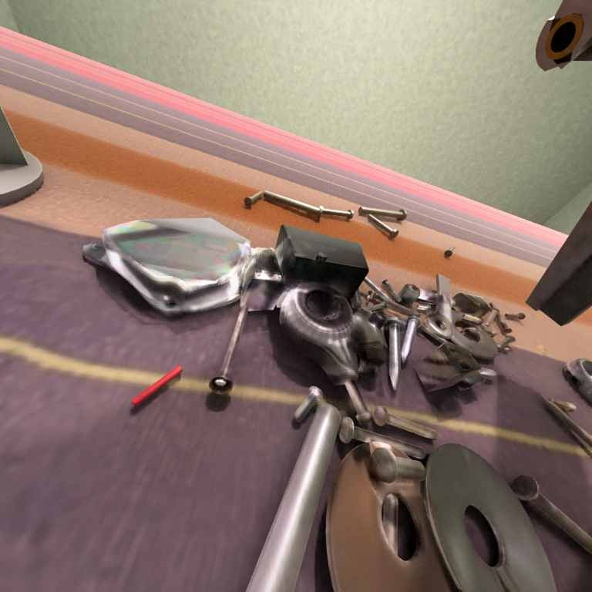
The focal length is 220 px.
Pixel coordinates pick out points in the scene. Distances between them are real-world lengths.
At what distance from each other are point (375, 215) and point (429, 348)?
0.129m

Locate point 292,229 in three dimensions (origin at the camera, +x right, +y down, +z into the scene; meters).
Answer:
(-0.001, -0.022, 0.072)

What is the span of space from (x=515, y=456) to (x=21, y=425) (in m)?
0.116

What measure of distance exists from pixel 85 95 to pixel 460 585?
351 millimetres

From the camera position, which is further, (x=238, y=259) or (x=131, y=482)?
(x=238, y=259)

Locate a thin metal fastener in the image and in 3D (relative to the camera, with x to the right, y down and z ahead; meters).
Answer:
[561,415], at (0.092, 0.041, 0.075)

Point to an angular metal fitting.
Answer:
(462, 365)

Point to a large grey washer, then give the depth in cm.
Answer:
[529, 563], 4.3 cm

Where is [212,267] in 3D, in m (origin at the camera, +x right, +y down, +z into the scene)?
(-0.025, -0.009, 0.066)

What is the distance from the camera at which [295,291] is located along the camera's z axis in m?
0.063

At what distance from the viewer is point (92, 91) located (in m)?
0.209

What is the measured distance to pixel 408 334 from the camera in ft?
0.265

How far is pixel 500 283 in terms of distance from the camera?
15.4 centimetres

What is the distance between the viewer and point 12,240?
65 mm

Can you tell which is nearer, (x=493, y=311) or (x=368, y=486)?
(x=368, y=486)

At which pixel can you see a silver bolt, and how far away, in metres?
[293,524], 0.034 metres

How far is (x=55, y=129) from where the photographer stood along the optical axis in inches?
4.98

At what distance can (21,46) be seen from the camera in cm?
26.1

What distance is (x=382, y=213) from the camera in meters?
0.178

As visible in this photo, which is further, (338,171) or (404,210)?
(338,171)

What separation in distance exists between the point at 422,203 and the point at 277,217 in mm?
240

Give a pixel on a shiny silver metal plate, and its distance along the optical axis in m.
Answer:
(142, 253), 0.061 m
